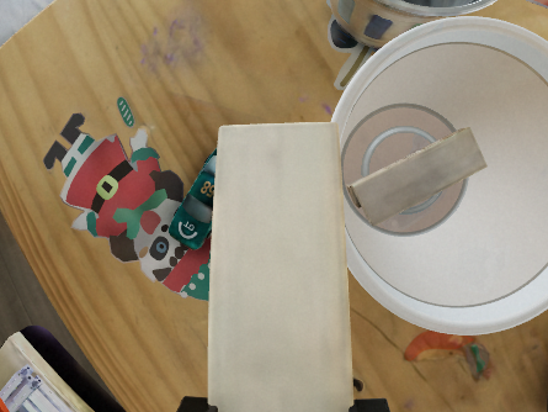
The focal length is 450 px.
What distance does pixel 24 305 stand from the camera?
1331 mm

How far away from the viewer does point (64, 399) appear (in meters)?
0.60

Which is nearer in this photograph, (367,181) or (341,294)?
(341,294)

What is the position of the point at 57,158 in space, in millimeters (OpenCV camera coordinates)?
(-156, -33, 297)

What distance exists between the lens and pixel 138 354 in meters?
0.31

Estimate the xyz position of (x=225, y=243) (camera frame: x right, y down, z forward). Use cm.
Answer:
(-0.9, 0.7, 8.1)

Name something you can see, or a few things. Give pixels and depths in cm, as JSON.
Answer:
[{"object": "wooden block", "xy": [262, 254], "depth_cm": 8.0}]

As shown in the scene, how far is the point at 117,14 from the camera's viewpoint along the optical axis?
284 mm

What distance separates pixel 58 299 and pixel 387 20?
0.29 m

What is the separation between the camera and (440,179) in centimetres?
23.8

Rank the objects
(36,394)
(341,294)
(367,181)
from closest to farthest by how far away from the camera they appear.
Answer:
(341,294), (367,181), (36,394)

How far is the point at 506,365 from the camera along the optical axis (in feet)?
0.94

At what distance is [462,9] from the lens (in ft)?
0.50

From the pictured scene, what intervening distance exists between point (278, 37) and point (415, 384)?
0.844ft

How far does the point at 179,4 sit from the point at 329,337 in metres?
0.27

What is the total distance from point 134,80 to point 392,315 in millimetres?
235

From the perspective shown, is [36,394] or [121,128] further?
[36,394]

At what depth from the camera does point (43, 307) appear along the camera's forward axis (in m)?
1.32
